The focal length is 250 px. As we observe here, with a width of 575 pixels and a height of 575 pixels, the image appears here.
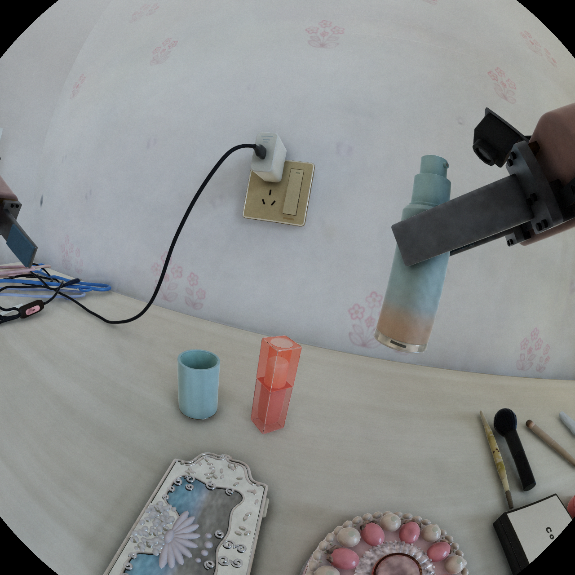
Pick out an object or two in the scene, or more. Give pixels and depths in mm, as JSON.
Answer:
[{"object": "translucent red cosmetic tube", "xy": [276, 361], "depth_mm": 157}, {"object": "gold wall socket", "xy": [286, 192], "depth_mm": 315}, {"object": "yellow thin brush", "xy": [495, 449], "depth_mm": 141}, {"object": "light blue hollow cylinder", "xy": [202, 367], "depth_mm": 191}, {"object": "white wall charger", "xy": [271, 173], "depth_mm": 272}]

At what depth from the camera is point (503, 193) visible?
82 mm

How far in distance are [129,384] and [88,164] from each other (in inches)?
19.54

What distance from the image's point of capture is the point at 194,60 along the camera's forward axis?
311mm

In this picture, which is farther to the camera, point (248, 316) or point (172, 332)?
point (248, 316)

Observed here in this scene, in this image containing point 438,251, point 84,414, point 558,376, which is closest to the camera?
point 438,251

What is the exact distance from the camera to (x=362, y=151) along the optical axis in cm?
30.1

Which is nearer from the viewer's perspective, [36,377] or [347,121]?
[36,377]

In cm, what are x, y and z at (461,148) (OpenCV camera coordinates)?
(25.5, -20.3, 27.1)

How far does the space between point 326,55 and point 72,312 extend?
555 millimetres

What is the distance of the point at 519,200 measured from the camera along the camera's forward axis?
77 mm

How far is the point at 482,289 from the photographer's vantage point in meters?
0.299

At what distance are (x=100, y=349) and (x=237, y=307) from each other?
20.1 centimetres

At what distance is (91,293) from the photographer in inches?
14.81

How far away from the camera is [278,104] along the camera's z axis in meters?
0.307

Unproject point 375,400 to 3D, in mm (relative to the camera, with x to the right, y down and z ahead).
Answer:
(93, 119, 237)

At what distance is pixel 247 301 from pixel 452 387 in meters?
0.315

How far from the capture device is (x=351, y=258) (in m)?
0.329
